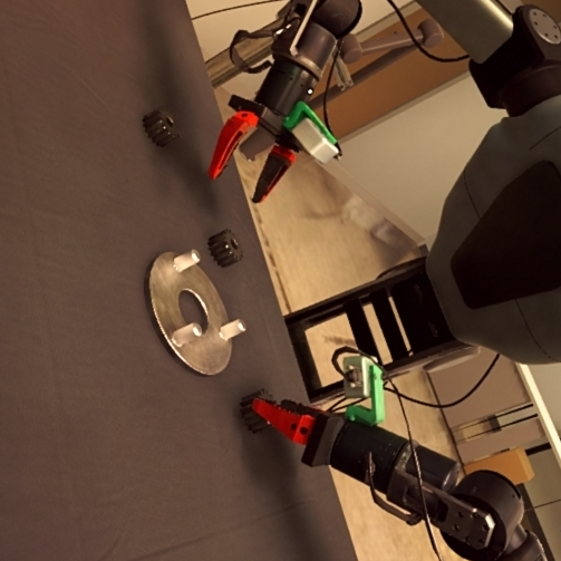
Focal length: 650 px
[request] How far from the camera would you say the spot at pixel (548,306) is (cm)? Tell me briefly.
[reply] I'd say 83.6 cm.
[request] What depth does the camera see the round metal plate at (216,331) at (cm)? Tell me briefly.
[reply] Roughly 71.1 cm.
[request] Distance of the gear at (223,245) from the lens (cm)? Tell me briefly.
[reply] It's 78.7 cm away.
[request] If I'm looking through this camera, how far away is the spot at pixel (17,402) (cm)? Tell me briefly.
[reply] The depth is 45.1 cm.
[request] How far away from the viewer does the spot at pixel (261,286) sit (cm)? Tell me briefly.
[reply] About 88.4 cm from the camera.
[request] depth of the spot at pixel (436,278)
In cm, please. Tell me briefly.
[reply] Looks like 104.3 cm.
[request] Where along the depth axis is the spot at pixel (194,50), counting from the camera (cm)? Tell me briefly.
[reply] Maybe 103.0 cm.
